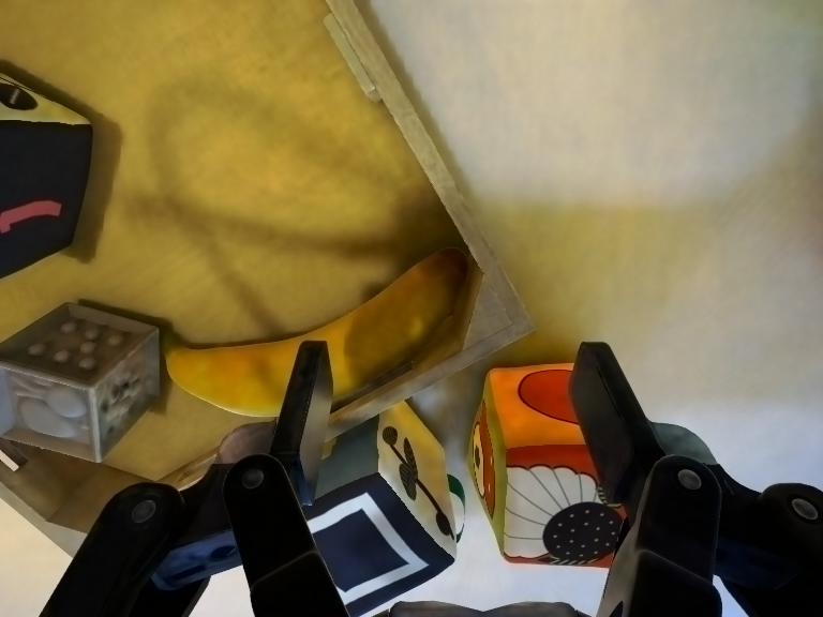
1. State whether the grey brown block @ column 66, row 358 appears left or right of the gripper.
Left, that's it.
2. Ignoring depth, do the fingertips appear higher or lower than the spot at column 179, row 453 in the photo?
The fingertips are higher in the photo.
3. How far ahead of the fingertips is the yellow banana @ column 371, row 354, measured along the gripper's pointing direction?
The yellow banana is 2.7 in ahead.
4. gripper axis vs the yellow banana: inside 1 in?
no
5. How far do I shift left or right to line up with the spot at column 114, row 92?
Approximately 6.3 in left.
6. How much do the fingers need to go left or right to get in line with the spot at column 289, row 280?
Best guess: 3.2 in left.
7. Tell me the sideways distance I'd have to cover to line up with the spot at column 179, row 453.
Approximately 6.5 in left.
